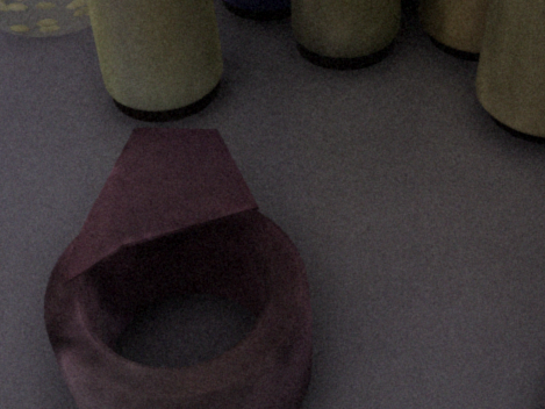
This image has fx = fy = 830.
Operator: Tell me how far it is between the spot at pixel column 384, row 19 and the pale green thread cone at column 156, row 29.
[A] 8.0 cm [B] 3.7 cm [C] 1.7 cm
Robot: A
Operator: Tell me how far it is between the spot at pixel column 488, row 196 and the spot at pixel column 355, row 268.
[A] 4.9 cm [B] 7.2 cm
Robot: A
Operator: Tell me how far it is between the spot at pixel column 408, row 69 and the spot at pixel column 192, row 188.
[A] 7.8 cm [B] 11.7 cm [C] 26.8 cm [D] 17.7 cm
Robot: B
